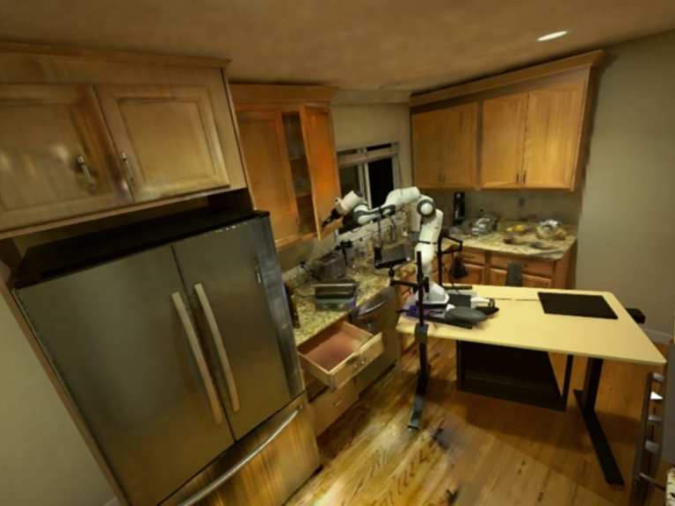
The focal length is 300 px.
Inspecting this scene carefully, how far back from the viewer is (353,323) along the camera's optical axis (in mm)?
2204

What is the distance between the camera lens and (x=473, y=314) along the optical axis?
5.832ft

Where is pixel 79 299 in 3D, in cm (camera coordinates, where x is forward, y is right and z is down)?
(93.3, -85.1, 15.2)

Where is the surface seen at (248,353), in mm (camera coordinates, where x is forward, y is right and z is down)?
(1425, -440, 493)

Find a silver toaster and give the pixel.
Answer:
(332, 264)

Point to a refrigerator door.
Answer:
(243, 357)

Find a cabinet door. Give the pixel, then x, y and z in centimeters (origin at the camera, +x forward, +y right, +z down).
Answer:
[322,168], at (204.6, -11.3, -58.6)

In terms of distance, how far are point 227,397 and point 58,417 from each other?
1038mm

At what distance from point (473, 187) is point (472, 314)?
1763 mm

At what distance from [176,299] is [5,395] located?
1.169 metres

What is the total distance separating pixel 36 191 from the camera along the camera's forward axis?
95.0 cm

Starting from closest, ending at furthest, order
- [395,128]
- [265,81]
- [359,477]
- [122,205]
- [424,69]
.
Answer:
[122,205], [265,81], [359,477], [424,69], [395,128]

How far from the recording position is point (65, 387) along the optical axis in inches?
37.36

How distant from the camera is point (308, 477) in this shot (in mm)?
1914

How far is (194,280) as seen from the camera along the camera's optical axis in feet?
3.925

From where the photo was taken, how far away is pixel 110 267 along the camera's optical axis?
98.2cm

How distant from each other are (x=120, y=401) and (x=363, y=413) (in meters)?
1.766

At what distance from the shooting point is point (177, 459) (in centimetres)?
125.2

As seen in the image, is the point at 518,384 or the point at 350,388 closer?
the point at 518,384

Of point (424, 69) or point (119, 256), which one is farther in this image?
point (424, 69)
